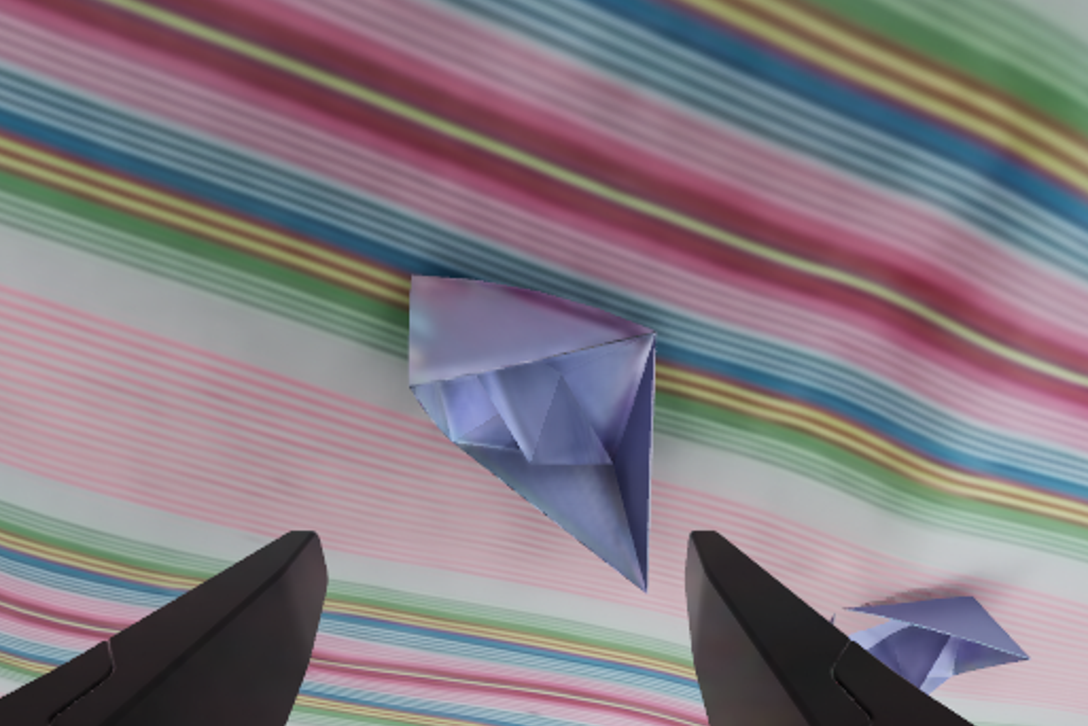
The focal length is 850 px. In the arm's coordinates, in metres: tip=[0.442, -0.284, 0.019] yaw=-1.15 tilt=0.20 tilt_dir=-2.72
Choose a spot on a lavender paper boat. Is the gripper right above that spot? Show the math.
Lavender paper boat: pixel (586, 453)
Spot straight below the gripper: (518, 347)
Gap right in the image ≈ 0.013 m
Gap up in the image ≈ -0.025 m
Image right, in the arm's axes = (cos(yaw), sin(yaw)) = (cos(-1.15), sin(-1.15)) = (0.408, -0.913)
Image up, in the arm's axes = (-sin(yaw), cos(yaw)) = (0.913, 0.408)
Move = gap right × image right + gap up × image up = 0.013 × (0.408, -0.913) + (-0.025) × (0.913, 0.408) = (-0.018, -0.022) m
Goal = tip + move = (0.442, -0.284) + (-0.018, -0.022) = (0.424, -0.306) m
Distance to move = √((-0.018)² + (-0.022)²) = 0.028 m
Lined up (within 0.02 m)? 0.028 ≥ 0.02, so no
